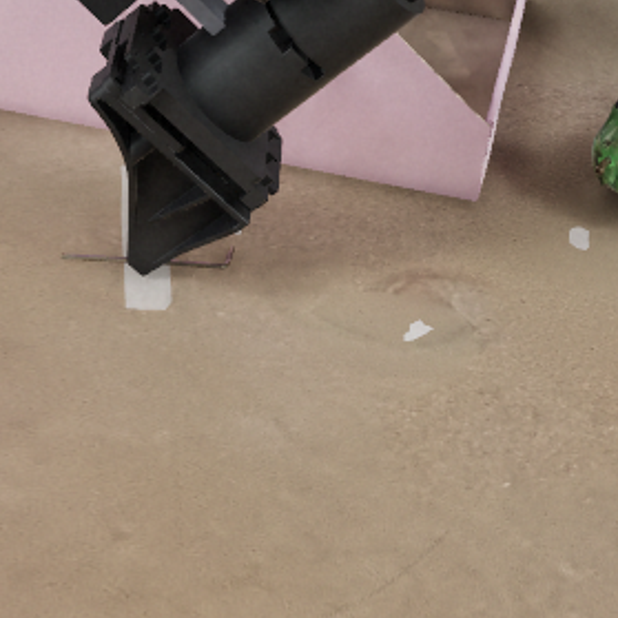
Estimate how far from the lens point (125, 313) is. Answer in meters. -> Seen from the camera, point (125, 313) lies at a depth of 0.760 metres.
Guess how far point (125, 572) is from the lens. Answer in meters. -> The camera depth at point (125, 572) is 0.635 metres.
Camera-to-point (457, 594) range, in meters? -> As far as I can tell, point (457, 594) is 0.642 metres from the camera.
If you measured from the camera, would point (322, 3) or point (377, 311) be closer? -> The nearer to the camera, of point (322, 3) and point (377, 311), is point (322, 3).
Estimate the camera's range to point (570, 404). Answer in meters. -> The distance between the lens and point (570, 404) is 0.738 metres.
